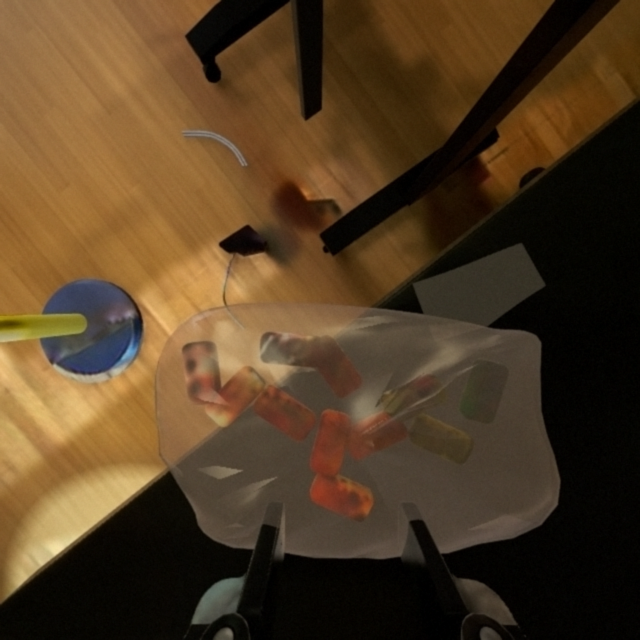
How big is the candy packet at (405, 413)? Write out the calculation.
True span: about 14.2 cm
Opposite edges: (166, 464), (540, 386)
Apparent span = sqrt((540 - 166)^2 + (464 - 386)^2) = 382 px
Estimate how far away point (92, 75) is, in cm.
75.7
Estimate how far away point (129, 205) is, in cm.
77.9
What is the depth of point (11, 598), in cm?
10.6
